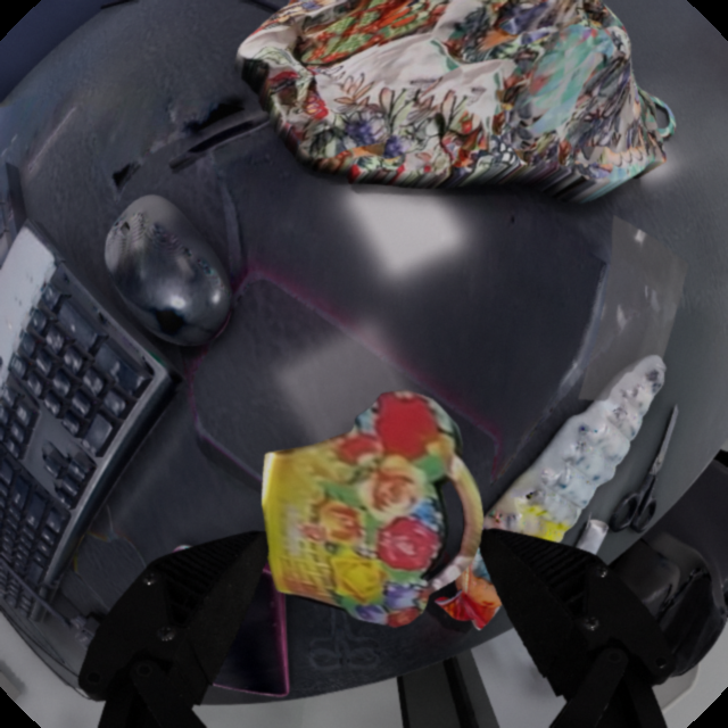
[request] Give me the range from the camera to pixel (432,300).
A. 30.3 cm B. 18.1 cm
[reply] B. 18.1 cm
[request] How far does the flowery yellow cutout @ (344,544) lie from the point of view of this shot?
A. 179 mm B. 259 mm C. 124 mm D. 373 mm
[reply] C. 124 mm
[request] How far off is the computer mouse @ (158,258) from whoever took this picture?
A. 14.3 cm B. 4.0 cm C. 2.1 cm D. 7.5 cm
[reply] A. 14.3 cm
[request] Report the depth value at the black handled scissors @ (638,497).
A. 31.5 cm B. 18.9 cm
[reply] B. 18.9 cm
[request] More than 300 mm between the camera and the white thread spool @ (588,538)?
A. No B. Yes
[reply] A. No
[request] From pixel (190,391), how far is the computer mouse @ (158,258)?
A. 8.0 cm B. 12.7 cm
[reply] A. 8.0 cm
